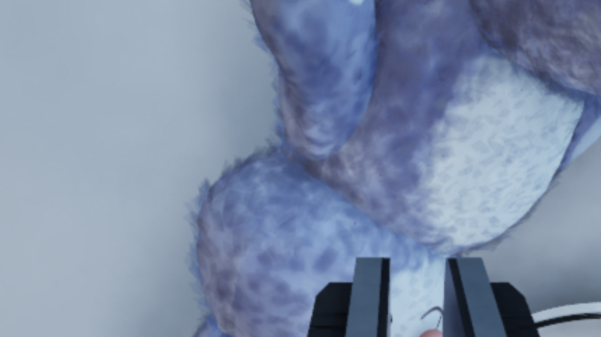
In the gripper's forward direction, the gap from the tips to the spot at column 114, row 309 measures 8 inches.
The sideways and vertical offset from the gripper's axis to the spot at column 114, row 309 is 6 inches to the left and 5 inches down.
